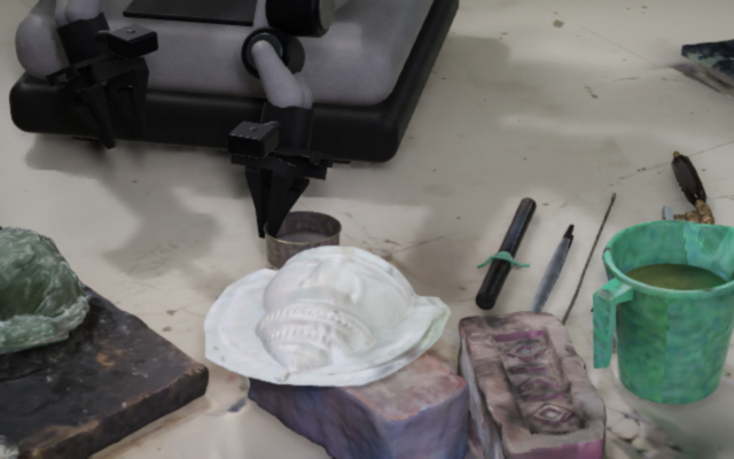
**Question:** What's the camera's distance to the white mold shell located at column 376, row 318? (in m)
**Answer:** 2.05 meters.

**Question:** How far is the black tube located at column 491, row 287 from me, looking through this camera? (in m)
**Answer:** 2.26 meters.

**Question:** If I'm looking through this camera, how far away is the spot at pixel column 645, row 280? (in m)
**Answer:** 2.12 meters.

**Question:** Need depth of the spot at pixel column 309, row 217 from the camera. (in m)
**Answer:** 2.29 meters.

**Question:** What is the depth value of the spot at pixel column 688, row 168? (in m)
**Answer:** 2.49 meters.

